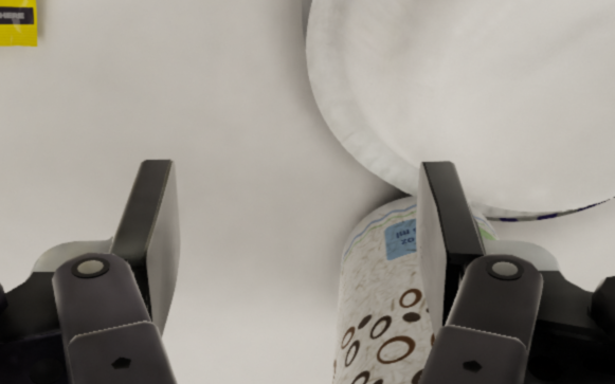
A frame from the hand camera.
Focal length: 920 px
[request] Determine whether the spot at (62, 357) is positioned farther from the camera than the spot at (394, 270). True or false?
[reply] false
[request] Determine whether the spot at (509, 128) is positioned farther from the camera than the spot at (34, 322). True or false?
[reply] true
[request] Determine whether the spot at (525, 314) is positioned farther from the camera than the spot at (543, 6). True or false?
[reply] false
[request] Guess how far the spot at (394, 65) is from the lens. Tell me briefly.
[reply] Close to 26.5 cm.
